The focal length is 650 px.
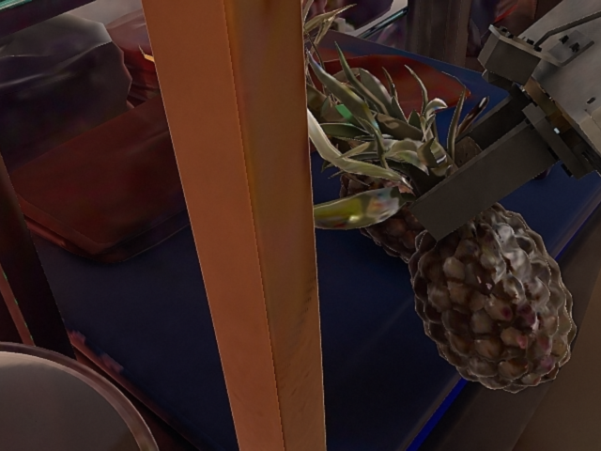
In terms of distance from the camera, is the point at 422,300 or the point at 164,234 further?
the point at 164,234

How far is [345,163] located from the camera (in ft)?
1.093

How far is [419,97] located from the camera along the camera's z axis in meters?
0.766

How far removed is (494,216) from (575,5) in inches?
5.05

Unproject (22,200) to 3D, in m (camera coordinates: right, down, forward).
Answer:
(-0.265, -0.024, 0.615)

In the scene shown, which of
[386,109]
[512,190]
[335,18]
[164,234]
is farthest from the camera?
[335,18]

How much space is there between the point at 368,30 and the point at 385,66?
363 mm

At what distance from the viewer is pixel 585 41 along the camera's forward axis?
0.323 m

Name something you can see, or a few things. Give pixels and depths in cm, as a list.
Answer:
- pineapple [494,272]: 36.3 cm

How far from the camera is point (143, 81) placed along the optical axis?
0.853 meters

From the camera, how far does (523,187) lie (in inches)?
25.66

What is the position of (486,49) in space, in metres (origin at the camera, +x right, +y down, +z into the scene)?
(0.097, -0.091, 0.338)

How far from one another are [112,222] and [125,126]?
15.1 cm

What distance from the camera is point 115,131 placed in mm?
700

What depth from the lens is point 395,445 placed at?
45.1 centimetres

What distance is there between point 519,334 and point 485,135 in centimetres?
11.4

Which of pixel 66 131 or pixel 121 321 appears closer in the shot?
pixel 121 321

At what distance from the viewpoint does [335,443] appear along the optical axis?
0.446 meters
